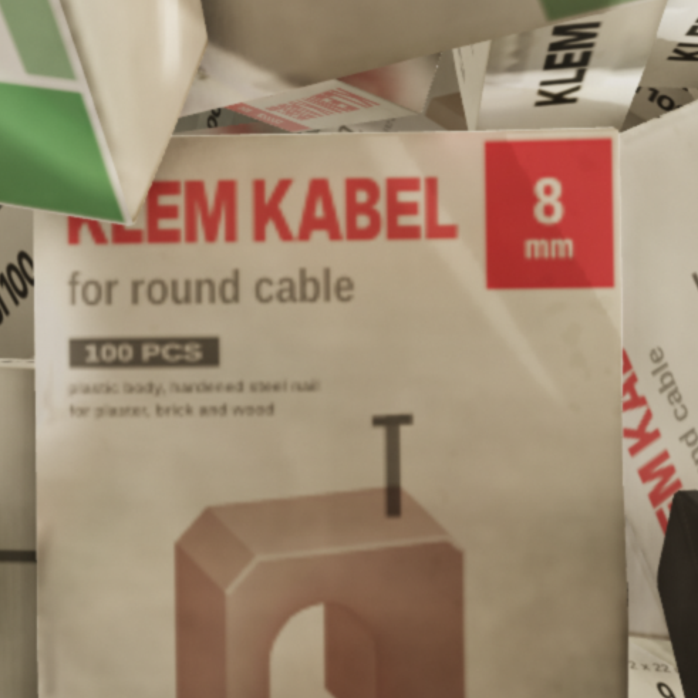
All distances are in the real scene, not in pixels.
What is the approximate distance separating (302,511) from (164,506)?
1.5cm

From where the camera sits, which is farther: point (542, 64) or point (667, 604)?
point (542, 64)

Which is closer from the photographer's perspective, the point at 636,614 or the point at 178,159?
the point at 178,159

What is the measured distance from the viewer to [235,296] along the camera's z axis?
11.0cm

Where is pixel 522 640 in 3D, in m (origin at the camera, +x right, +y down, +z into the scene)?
(0.019, 0.032, 0.111)

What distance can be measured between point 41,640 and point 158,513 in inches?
0.76

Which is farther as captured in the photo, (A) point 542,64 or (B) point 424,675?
(A) point 542,64

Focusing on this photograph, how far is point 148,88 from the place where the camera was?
76 mm

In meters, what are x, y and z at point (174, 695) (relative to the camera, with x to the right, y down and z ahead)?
(-0.019, 0.038, 0.111)

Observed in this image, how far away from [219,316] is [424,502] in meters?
0.03

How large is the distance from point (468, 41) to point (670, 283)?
73 millimetres

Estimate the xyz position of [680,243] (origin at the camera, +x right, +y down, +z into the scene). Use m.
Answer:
(0.049, -0.016, 0.151)

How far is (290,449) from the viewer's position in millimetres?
110

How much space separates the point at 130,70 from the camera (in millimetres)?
72

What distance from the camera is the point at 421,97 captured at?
14.1 cm

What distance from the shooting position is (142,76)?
7.4cm

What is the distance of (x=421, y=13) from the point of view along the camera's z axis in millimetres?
86

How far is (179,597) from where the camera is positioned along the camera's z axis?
11.1 cm

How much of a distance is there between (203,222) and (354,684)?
0.05 meters

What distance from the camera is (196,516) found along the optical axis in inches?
4.35

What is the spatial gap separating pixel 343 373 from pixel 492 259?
2.1 centimetres
